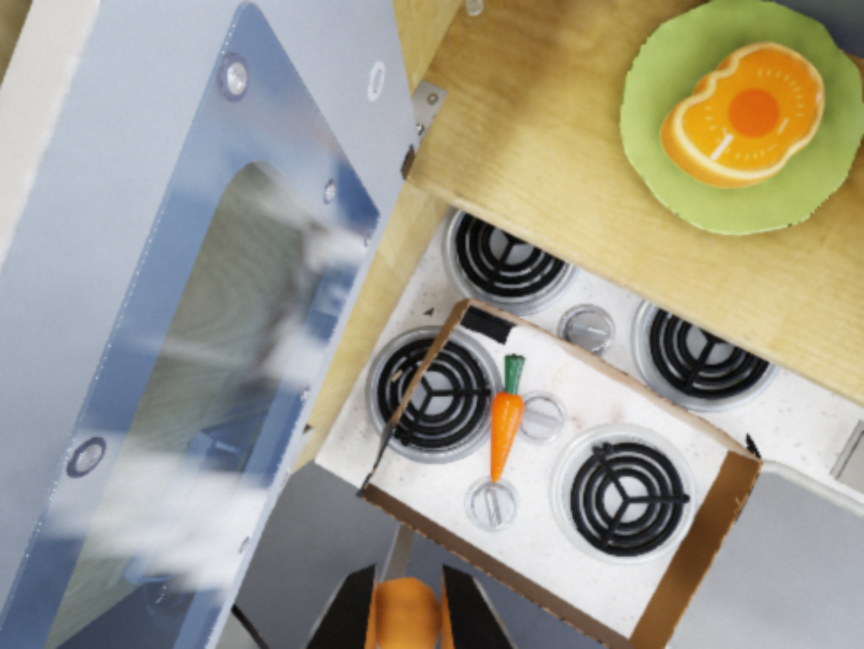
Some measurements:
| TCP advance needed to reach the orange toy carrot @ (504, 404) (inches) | 11.6 |
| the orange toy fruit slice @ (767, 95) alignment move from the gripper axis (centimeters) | 14.5 right, 16.3 up |
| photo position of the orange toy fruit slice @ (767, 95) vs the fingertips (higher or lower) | higher |
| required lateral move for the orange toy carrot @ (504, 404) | right |
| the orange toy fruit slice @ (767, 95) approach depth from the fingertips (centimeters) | 7.9 |
